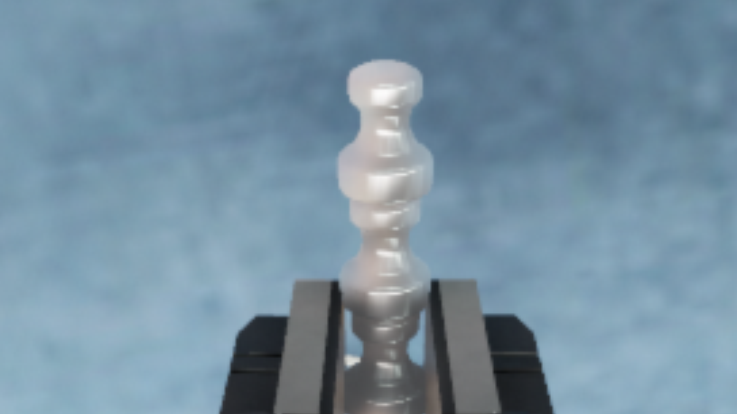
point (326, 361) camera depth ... 161 mm.
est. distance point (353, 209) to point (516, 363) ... 28 mm.
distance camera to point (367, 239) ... 174 mm.
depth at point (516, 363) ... 168 mm.
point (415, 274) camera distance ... 175 mm.
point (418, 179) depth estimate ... 168 mm.
